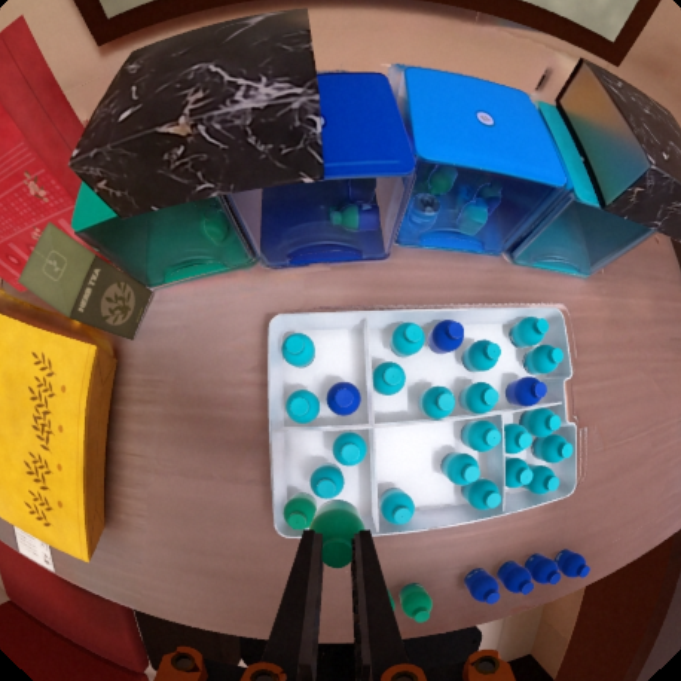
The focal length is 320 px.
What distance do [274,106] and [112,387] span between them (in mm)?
283

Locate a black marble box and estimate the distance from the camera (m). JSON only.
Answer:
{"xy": [158, 140], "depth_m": 0.113}

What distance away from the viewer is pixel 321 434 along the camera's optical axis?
9.88 inches

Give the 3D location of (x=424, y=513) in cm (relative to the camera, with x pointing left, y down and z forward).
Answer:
(-6.8, 14.1, 23.1)

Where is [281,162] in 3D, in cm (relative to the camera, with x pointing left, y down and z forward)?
(3.0, -9.2, 14.7)

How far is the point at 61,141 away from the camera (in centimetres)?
16.0

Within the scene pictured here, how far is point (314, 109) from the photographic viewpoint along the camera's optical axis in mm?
115

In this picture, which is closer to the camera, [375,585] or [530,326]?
[375,585]

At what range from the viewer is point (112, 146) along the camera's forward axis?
0.347ft

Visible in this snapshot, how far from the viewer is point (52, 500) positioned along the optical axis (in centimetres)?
16.6

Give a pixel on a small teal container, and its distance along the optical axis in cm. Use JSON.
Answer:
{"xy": [516, 467], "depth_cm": 21.4}

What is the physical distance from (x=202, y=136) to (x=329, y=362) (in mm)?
191

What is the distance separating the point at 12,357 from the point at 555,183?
0.464 meters

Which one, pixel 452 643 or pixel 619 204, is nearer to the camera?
pixel 619 204

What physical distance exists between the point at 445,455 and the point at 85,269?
0.321 metres

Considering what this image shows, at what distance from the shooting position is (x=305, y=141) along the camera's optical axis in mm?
134

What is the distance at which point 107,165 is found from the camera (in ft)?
0.382

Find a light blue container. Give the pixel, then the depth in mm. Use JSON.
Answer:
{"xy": [491, 153], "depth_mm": 175}

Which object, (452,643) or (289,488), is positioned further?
(452,643)

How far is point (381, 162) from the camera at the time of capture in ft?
0.558
